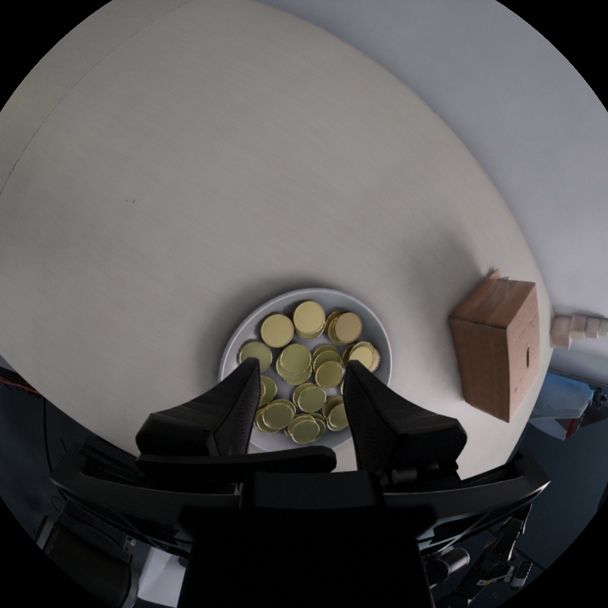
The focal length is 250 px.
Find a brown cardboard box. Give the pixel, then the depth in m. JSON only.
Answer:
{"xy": [496, 370], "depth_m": 0.270}

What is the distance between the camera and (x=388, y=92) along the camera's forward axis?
27.1 cm

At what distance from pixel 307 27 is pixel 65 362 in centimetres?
58.6

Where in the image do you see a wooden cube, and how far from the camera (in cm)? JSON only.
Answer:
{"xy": [560, 323], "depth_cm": 50.5}

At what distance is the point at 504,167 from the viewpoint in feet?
1.010

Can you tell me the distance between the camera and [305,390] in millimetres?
262

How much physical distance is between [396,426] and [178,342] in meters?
0.222

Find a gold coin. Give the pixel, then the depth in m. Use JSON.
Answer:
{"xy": [311, 322], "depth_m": 0.253}

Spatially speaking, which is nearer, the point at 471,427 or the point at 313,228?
the point at 313,228

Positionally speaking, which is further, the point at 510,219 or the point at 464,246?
the point at 510,219

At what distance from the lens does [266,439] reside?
0.251m

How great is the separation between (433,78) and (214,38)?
0.336 m

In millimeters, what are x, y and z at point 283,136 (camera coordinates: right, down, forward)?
(-23, -188, 235)

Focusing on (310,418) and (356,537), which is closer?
(356,537)

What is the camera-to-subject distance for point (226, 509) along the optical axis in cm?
3.2

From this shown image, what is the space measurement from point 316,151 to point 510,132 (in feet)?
1.131

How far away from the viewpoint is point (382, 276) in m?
0.287

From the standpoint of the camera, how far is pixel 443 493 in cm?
3.7

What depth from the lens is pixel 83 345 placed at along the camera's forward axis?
188 millimetres

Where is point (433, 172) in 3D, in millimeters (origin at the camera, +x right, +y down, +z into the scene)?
(196, -200, 304)
